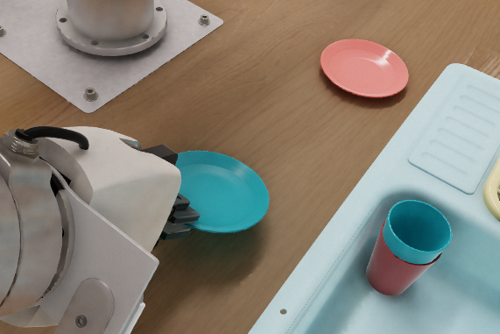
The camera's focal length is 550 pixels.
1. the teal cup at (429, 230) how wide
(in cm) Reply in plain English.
Close to 4.1 cm.
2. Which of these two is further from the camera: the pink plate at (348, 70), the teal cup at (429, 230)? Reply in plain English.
The pink plate is further.
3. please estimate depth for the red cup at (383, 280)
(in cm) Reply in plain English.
Maybe 38.2 cm.
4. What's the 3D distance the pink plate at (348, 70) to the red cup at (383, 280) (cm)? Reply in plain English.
About 30.3 cm.
